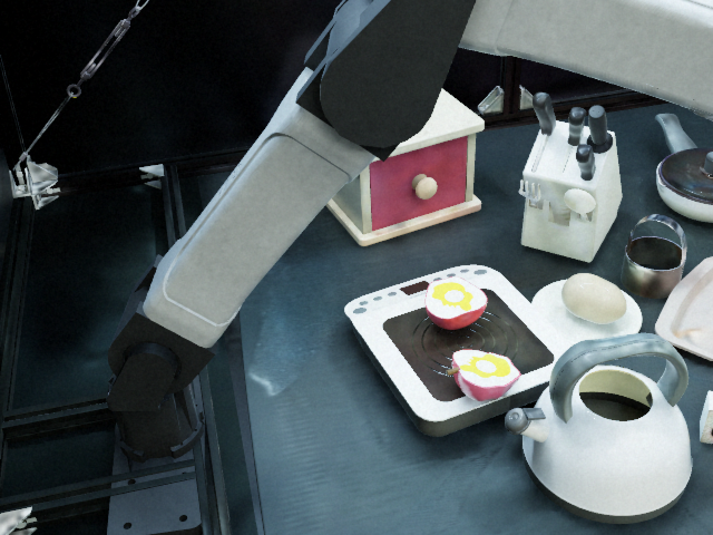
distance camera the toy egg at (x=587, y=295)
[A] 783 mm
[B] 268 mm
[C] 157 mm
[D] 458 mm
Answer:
A
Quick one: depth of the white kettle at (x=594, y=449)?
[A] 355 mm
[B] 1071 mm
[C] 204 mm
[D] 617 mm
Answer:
D
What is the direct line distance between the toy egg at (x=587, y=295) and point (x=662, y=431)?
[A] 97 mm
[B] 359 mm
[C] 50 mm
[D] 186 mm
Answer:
D
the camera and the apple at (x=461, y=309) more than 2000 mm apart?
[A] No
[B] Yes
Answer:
A
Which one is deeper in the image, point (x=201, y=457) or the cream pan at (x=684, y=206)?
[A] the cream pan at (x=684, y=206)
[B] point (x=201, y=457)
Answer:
A
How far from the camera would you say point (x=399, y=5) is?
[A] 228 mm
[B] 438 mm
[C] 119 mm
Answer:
B
